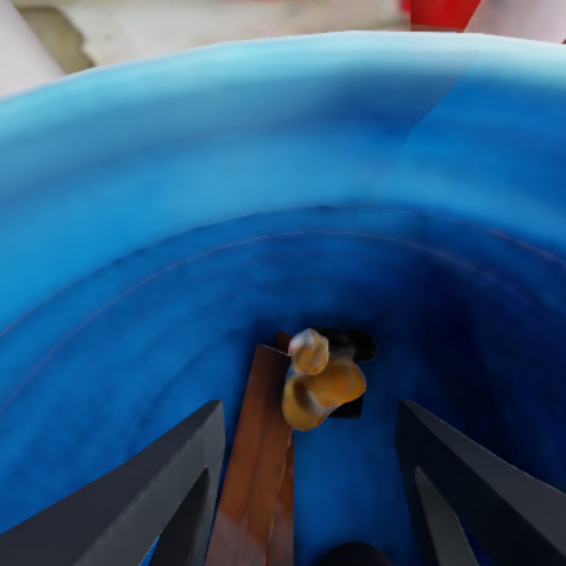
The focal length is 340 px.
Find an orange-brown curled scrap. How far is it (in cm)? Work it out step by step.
Location: (334, 375)
Endpoints: (283, 397), (343, 354)
Size in the image = √((343 - 283)² + (397 - 354)²) = 74 px
Actual size ≈ 2.8 cm
Depth = focal length · actual size / size in the image = 340 · 2.8 / 74 = 12.9 cm
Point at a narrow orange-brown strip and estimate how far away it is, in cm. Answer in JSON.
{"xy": [282, 541], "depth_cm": 13.0}
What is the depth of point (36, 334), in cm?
7.6
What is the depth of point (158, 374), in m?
0.142
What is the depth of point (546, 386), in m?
0.121
